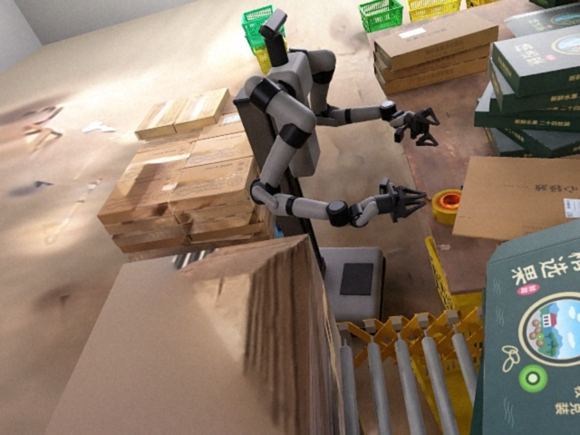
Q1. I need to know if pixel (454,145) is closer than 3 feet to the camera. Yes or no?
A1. no

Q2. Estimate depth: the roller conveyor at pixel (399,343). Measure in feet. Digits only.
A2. 3.7

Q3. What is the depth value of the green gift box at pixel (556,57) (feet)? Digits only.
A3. 4.1

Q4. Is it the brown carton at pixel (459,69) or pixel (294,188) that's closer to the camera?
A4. pixel (294,188)

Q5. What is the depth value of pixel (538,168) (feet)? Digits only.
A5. 4.0

